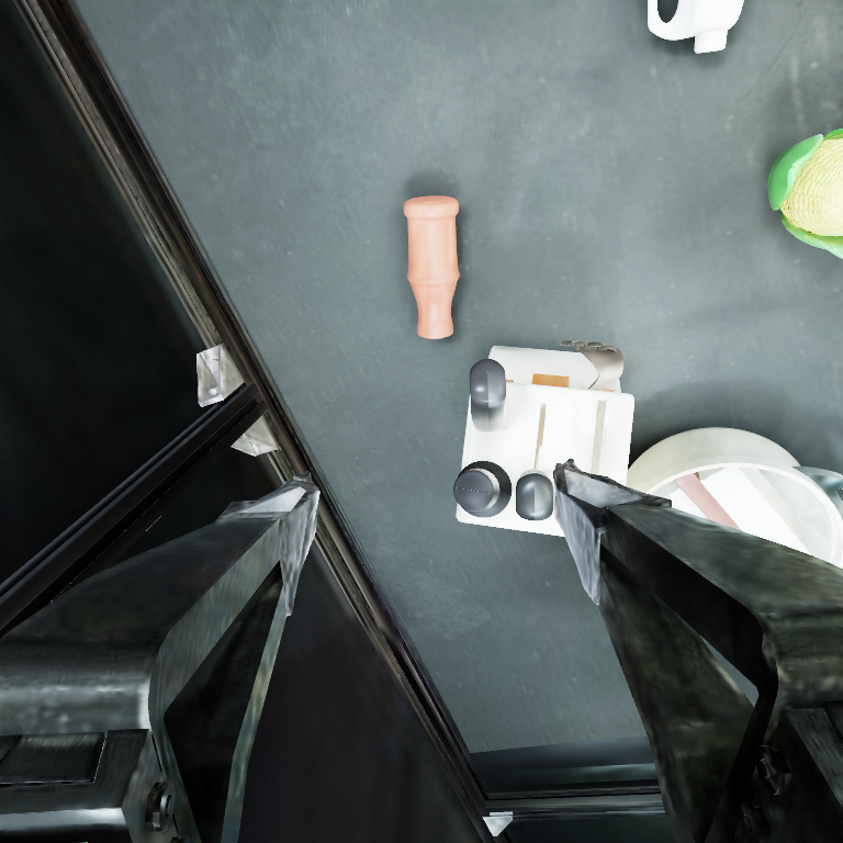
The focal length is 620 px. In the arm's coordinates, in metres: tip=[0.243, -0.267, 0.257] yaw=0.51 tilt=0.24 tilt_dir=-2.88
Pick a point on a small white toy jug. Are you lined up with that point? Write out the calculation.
Small white toy jug: at (708, 27)
Spot straight below the gripper: (513, 264)
Error right in the picture ~ 0.080 m
Error up in the picture ~ 0.109 m
Picture right, in the arm's axes = (cos(yaw), sin(yaw)) = (cos(0.51), sin(0.51)) = (0.873, 0.488)
Picture up, in the arm's axes = (-sin(yaw), cos(yaw)) = (-0.488, 0.873)
Move = error right * picture right + error up * picture up = 0.080 * (0.873, 0.488) + 0.109 * (-0.488, 0.873) = (0.017, 0.134) m
Target = tip + move = (0.243, -0.267) + (0.017, 0.134) = (0.260, -0.133) m
Length of the move = sqrt(0.017**2 + 0.134**2) = 0.135 m
Lined up (within 0.02 m)? 0.135 >= 0.02, so no
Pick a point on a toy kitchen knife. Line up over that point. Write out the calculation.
Toy kitchen knife: at (534, 502)
Spot straight below the gripper: (513, 264)
Error right in the picture ~ 0.024 m
Error up in the picture ~ -0.041 m
Picture right, in the arm's axes = (cos(yaw), sin(yaw)) = (cos(0.51), sin(0.51)) = (0.873, 0.488)
Picture up, in the arm's axes = (-sin(yaw), cos(yaw)) = (-0.488, 0.873)
Move = error right * picture right + error up * picture up = 0.024 * (0.873, 0.488) + (-0.041) * (-0.488, 0.873) = (0.041, -0.024) m
Target = tip + move = (0.243, -0.267) + (0.041, -0.024) = (0.284, -0.291) m
Length of the move = sqrt(0.041**2 + (-0.024)**2) = 0.048 m
Lined up to begin with (within 0.02 m)? 0.048 >= 0.02, so no
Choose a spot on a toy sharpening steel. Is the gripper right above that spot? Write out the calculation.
Toy sharpening steel: at (482, 494)
Spot straight below the gripper: (513, 264)
Error right in the picture ~ 0.006 m, ignoring height (the point only appears left of the landing spot because of the viewpoint)
Error up in the picture ~ -0.041 m
Picture right, in the arm's axes = (cos(yaw), sin(yaw)) = (cos(0.51), sin(0.51)) = (0.873, 0.488)
Picture up, in the arm's axes = (-sin(yaw), cos(yaw)) = (-0.488, 0.873)
Move = error right * picture right + error up * picture up = 0.006 * (0.873, 0.488) + (-0.041) * (-0.488, 0.873) = (0.025, -0.033) m
Target = tip + move = (0.243, -0.267) + (0.025, -0.033) = (0.268, -0.300) m
Length of the move = sqrt(0.025**2 + (-0.033)**2) = 0.041 m
Lined up (within 0.02 m)? 0.041 >= 0.02, so no
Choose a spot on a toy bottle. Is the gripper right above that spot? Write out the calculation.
Toy bottle: at (424, 248)
Spot straight below the gripper: (513, 264)
Error right in the picture ~ -0.045 m
Error up in the picture ~ 0.014 m
Picture right, in the arm's axes = (cos(yaw), sin(yaw)) = (cos(0.51), sin(0.51)) = (0.873, 0.488)
Picture up, in the arm's axes = (-sin(yaw), cos(yaw)) = (-0.488, 0.873)
Move = error right * picture right + error up * picture up = -0.045 * (0.873, 0.488) + 0.014 * (-0.488, 0.873) = (-0.046, -0.010) m
Target = tip + move = (0.243, -0.267) + (-0.046, -0.010) = (0.197, -0.277) m
Length of the move = sqrt((-0.046)**2 + (-0.010)**2) = 0.047 m
Lined up (within 0.02 m)? 0.047 >= 0.02, so no
